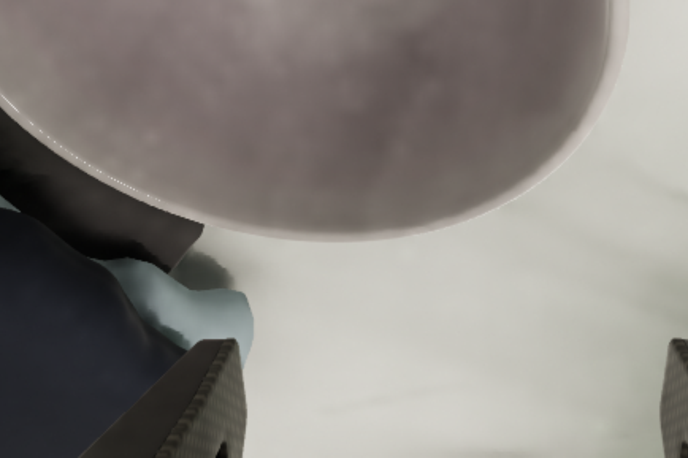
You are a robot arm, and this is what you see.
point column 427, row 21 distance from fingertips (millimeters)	104
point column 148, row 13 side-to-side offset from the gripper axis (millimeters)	62 to the left
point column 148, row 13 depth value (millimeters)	214
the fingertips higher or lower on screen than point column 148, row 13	lower
